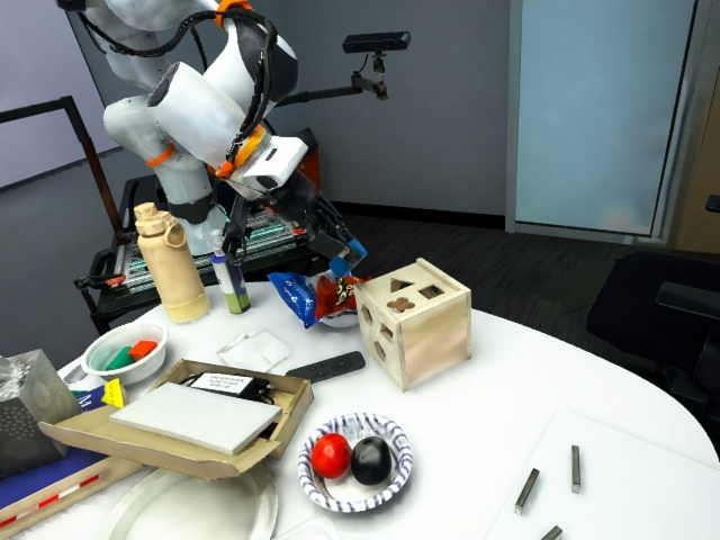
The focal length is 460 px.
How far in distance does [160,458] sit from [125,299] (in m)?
0.685

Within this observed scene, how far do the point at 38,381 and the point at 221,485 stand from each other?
0.975 feet

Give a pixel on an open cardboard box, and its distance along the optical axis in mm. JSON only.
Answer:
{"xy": [122, 439], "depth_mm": 626}

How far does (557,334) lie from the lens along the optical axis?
6.398ft

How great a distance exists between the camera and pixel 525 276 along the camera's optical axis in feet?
7.761

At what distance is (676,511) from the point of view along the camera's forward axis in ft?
1.704

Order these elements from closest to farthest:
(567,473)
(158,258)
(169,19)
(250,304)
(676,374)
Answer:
(567,473)
(169,19)
(158,258)
(250,304)
(676,374)

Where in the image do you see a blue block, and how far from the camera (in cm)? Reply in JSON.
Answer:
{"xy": [339, 263], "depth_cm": 71.7}

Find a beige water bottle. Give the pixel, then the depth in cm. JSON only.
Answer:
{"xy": [176, 263], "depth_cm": 93.9}

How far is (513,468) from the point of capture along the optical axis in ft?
1.962

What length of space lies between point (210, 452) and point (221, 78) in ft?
1.620

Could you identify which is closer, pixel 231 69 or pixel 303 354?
pixel 231 69

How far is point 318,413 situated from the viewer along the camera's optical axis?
2.381ft

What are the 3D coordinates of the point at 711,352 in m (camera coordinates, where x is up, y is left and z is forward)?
(-0.174, -0.740, 0.960)

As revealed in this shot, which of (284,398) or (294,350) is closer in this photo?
(284,398)

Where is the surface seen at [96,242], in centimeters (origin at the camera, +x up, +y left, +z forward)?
(12.3, 117.5, 203.3)

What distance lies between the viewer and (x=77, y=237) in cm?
195.9

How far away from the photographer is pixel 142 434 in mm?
641

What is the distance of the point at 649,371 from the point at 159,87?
1.859 metres

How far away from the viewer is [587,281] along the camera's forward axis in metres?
2.249

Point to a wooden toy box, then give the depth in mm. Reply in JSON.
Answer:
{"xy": [433, 330], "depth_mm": 711}
